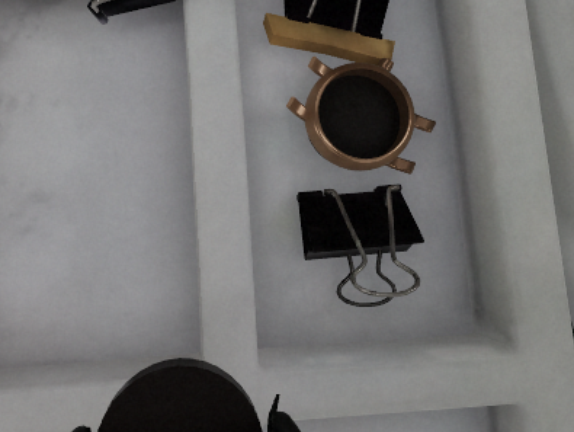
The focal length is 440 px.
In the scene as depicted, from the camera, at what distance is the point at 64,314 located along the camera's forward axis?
0.524ft

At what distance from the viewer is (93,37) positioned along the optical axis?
0.534 ft

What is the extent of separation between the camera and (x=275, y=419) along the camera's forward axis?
3.63 inches

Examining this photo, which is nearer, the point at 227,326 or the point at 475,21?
the point at 227,326

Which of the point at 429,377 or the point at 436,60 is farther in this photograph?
the point at 436,60

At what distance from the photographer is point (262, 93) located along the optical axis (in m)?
0.177

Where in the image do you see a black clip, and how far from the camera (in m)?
(348,22), 0.176 m

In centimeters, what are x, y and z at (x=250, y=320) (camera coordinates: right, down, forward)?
(-1.3, 3.5, 15.3)

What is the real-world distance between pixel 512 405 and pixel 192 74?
0.161 meters

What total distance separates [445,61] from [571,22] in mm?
48

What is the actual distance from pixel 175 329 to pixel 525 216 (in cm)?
13.4

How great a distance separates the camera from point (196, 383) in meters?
0.091

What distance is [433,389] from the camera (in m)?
0.165

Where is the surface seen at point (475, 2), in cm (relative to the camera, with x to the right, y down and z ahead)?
(7.0, -8.2, 17.2)

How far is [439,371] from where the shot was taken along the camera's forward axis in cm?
16.5

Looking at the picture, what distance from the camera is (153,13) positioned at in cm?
16.8

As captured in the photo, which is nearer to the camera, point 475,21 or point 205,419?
point 205,419

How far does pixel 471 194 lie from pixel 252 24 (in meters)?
0.111
